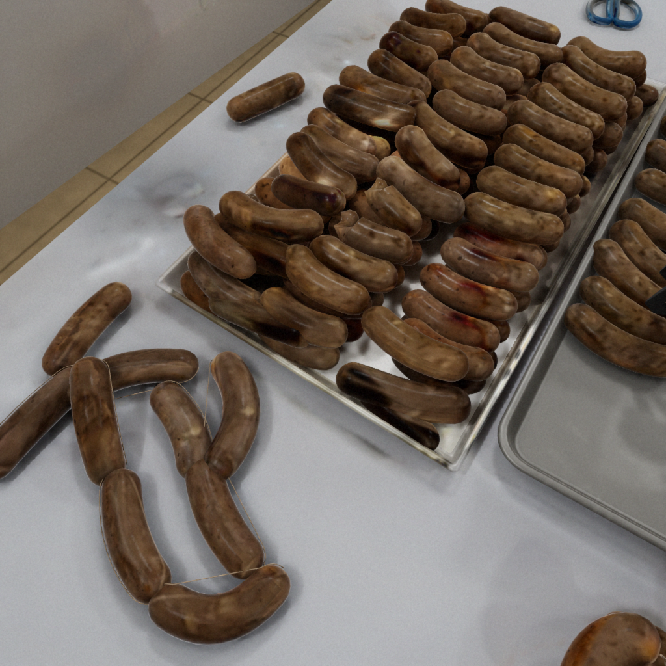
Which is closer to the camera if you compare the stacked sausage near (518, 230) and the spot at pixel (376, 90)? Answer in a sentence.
In the comparison between the stacked sausage near (518, 230) and the spot at pixel (376, 90), the closer to the camera is the stacked sausage near (518, 230).

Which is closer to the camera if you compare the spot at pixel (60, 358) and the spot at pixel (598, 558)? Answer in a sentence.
In the comparison between the spot at pixel (60, 358) and the spot at pixel (598, 558), the closer to the camera is the spot at pixel (598, 558).

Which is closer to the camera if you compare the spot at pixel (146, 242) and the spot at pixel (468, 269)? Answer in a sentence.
In the comparison between the spot at pixel (146, 242) and the spot at pixel (468, 269), the closer to the camera is the spot at pixel (468, 269).

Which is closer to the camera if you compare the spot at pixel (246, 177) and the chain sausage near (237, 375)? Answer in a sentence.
In the comparison between the spot at pixel (246, 177) and the chain sausage near (237, 375), the closer to the camera is the chain sausage near (237, 375).

